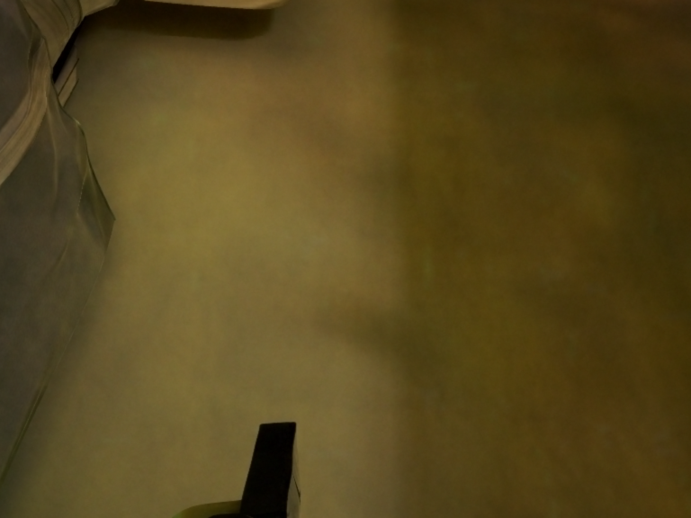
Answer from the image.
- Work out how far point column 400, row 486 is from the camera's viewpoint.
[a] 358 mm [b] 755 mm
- [b] 755 mm
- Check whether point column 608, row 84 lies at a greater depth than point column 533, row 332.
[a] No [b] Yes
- [b] Yes
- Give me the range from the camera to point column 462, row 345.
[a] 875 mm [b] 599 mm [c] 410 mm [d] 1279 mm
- [a] 875 mm
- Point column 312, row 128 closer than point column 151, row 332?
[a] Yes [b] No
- [b] No
